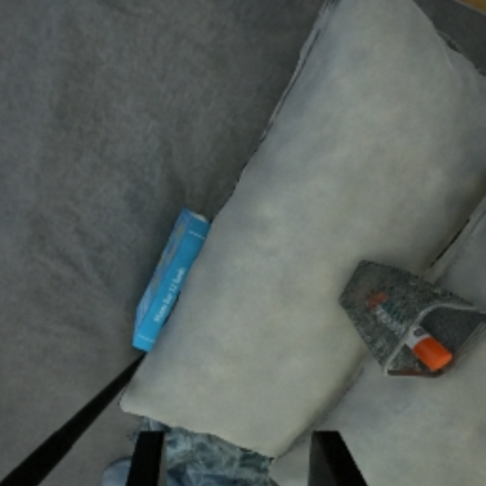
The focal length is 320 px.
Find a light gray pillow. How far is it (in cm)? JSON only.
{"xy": [395, 188], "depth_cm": 37.4}
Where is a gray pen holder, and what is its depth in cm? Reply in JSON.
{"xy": [428, 306], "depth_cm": 30.2}
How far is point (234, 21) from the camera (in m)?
0.482
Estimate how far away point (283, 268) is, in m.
0.416
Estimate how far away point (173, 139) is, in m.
0.578
